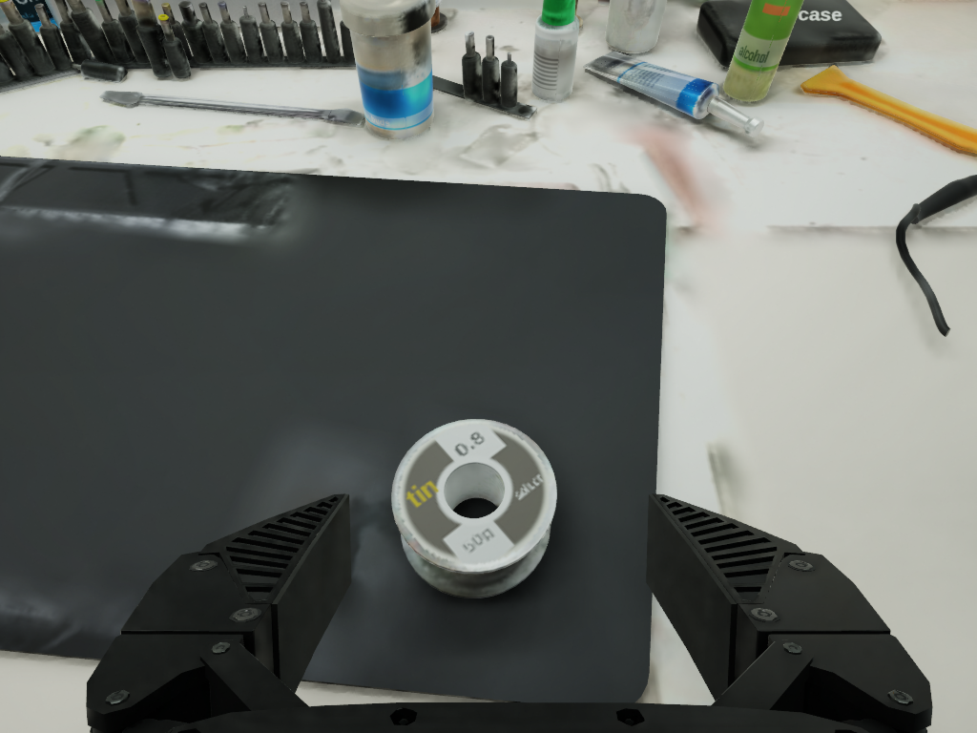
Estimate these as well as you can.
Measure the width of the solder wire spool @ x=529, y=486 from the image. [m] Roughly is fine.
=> 0.06m.
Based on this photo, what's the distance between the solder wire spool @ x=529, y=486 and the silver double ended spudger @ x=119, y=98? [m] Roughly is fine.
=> 0.39m.
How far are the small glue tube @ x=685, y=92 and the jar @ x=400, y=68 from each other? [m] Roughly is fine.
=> 0.18m.
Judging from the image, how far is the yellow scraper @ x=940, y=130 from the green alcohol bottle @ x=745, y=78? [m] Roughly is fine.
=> 0.12m.
